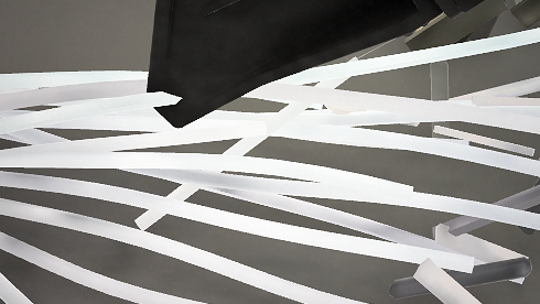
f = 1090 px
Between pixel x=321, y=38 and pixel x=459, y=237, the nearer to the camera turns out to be pixel x=321, y=38.
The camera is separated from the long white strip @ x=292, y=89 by 27.3 cm.
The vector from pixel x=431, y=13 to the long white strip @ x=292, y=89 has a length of 5.4 cm.
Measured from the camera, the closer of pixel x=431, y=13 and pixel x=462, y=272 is pixel x=431, y=13.
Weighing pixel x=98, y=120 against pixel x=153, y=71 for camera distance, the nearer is pixel x=153, y=71.
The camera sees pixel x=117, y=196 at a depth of 29.4 cm.
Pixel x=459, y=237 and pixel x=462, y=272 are 1.4 cm apart.
